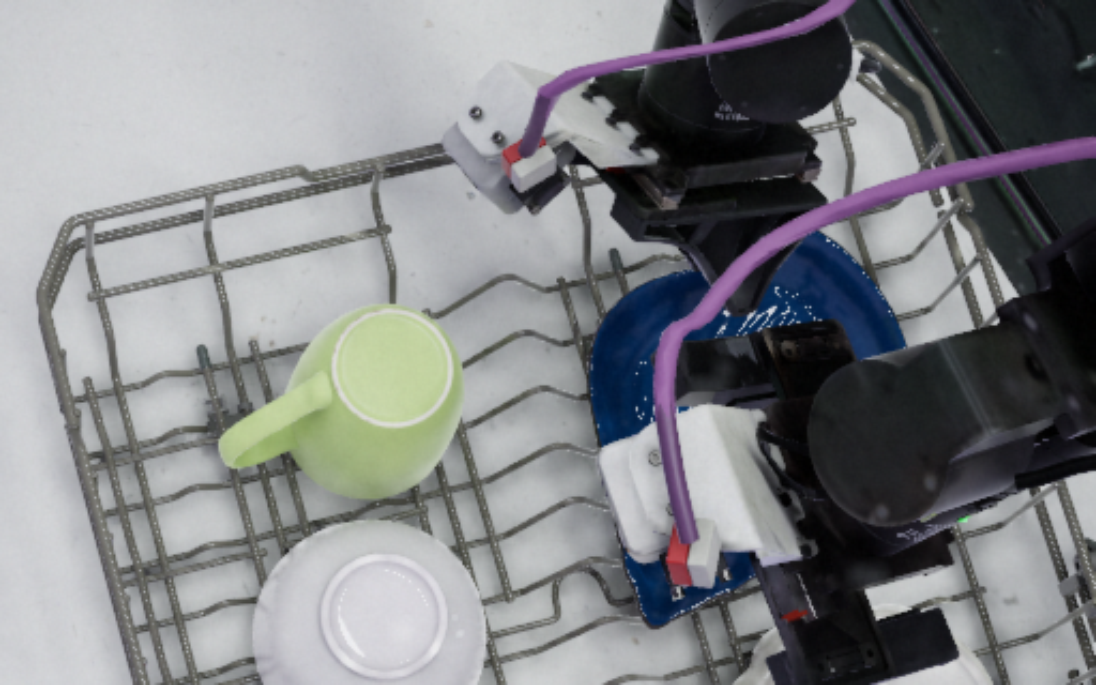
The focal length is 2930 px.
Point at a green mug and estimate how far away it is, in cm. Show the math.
Pixel: (339, 422)
Edge pixels: (297, 361), (423, 479)
Span in pixels = sqrt((423 - 297)**2 + (479 - 361)**2) = 173 px
Actual span ~ 8.6 cm
Distance = focal length * actual span / span in pixels = 2930 * 8.6 / 173 = 145.7 cm
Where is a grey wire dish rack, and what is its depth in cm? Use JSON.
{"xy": [73, 427], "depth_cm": 131.8}
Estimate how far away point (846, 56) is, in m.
1.146
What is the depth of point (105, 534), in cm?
130.6
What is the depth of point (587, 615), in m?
1.429
